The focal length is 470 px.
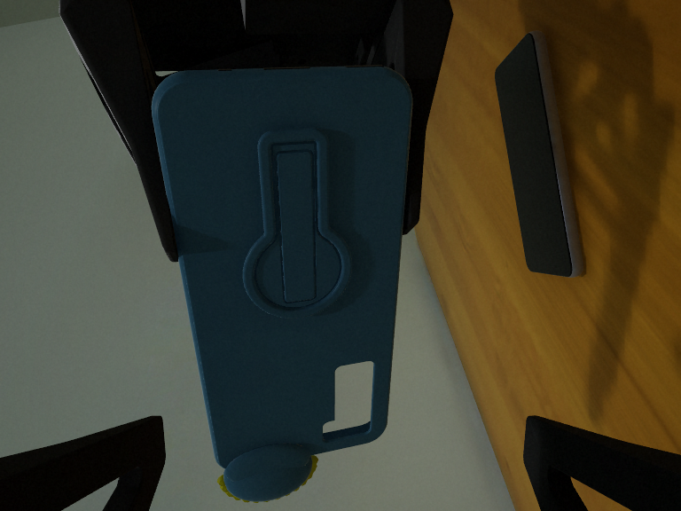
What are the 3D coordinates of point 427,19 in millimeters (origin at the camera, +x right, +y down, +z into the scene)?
(30, -80, 161)

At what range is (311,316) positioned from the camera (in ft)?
0.581

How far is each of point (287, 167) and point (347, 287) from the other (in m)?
0.053

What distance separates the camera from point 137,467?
0.115 meters

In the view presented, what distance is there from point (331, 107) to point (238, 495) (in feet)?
0.565

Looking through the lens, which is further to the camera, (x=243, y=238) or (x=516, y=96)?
(x=516, y=96)

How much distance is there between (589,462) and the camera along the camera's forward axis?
98mm

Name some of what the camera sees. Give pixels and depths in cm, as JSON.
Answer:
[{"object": "blue phone case", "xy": [248, 199], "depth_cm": 14.9}]

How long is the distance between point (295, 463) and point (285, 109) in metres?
0.154

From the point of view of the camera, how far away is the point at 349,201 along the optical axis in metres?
0.159

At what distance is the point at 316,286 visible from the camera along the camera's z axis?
6.72 inches

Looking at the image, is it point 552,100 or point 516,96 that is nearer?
point 552,100

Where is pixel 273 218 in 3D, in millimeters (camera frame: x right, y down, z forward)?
(-22, -12, 153)

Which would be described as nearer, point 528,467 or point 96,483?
point 96,483

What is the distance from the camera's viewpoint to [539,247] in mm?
343

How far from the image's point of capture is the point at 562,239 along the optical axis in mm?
305

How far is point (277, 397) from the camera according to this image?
192 mm

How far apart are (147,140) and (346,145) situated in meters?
0.061
